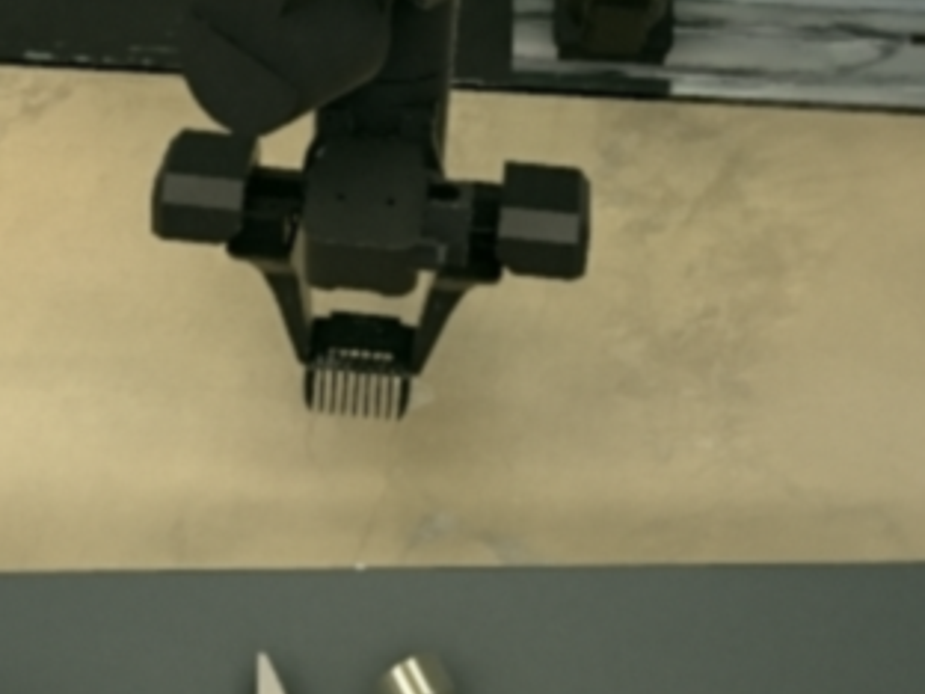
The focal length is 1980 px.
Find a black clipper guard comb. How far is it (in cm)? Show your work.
Position in the image: (375, 330)
Opposite edges: (305, 359), (412, 370)
Span in pixels = sqrt((412 - 305)^2 + (370 - 359)^2) = 108 px
Actual span ≈ 4.8 cm
Depth = focal length * actual span / span in pixels = 1980 * 4.8 / 108 = 88.0 cm
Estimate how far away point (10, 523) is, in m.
0.95
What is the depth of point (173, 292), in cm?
101.1
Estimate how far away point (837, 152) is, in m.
1.06
